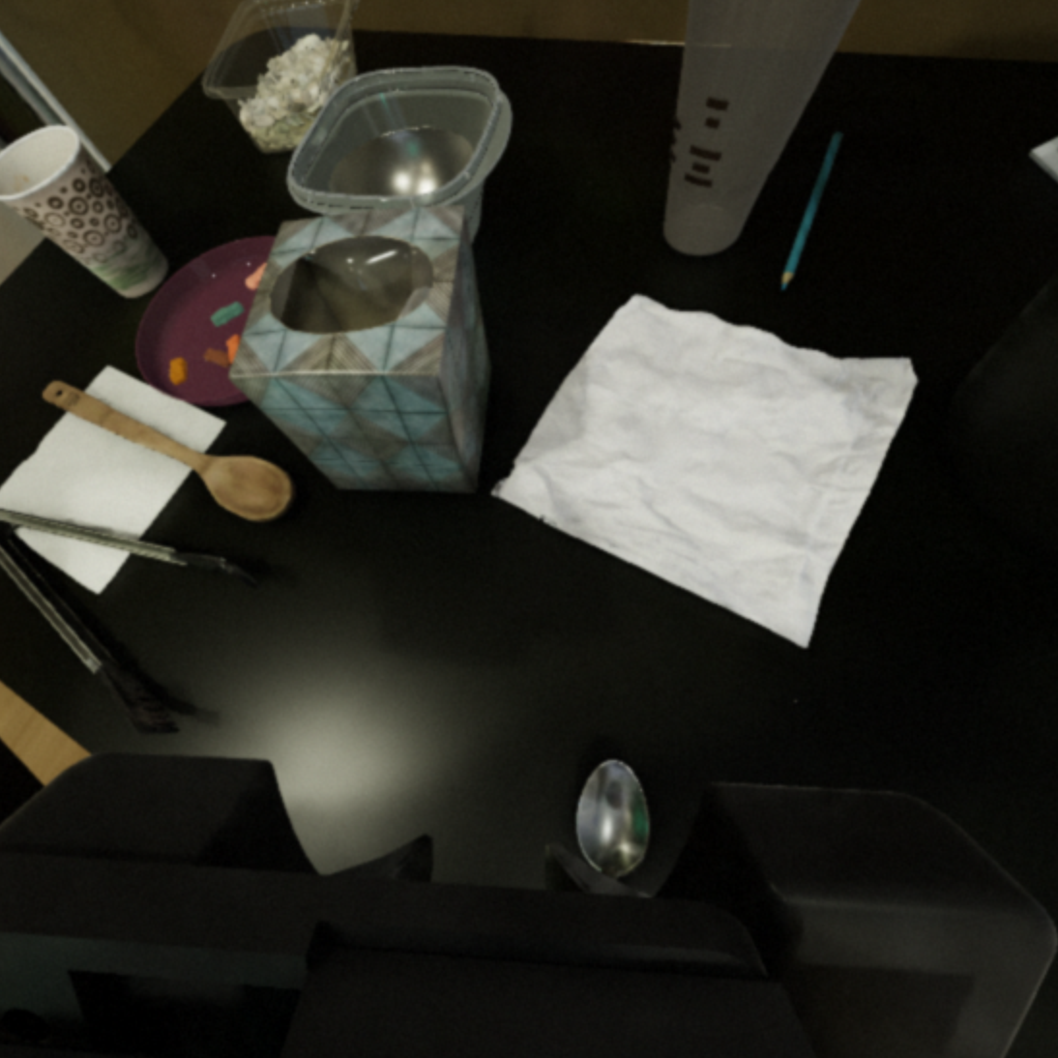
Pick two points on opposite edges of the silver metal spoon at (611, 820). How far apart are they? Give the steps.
Actual size: about 3.7 cm
Edges: (576, 820), (649, 820)
Size in pixels = 649 - 576 = 73 px
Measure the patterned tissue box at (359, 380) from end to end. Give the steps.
Actual size: about 16.7 cm
Edges: (359, 212), (359, 489)
Size in pixels = 489 - 212 = 277 px
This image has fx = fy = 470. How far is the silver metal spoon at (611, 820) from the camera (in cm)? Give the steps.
Depth = focal length * actual size / size in pixels = 470 * 3.7 / 73 = 23.8 cm
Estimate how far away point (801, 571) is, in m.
0.28
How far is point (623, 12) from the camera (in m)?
0.48
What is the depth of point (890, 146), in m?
0.39
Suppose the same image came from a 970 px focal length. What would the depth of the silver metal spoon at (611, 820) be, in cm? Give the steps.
Depth = focal length * actual size / size in pixels = 970 * 3.7 / 73 = 49.2 cm
